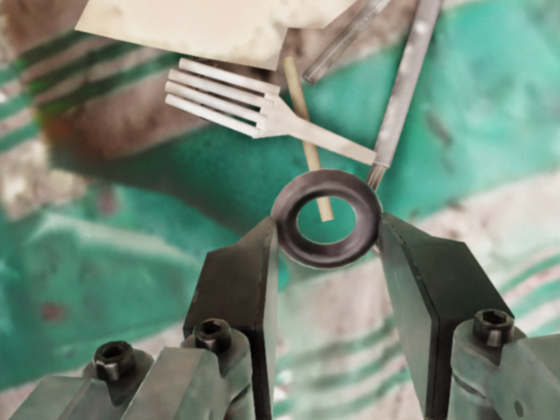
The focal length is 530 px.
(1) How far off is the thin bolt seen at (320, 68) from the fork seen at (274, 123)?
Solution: 3.2 centimetres
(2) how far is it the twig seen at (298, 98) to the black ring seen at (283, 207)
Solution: 11.0 centimetres
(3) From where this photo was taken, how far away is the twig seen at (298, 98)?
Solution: 22.9 centimetres
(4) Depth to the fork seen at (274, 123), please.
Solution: 22.1 centimetres
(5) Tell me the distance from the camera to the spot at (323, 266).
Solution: 13.8 centimetres
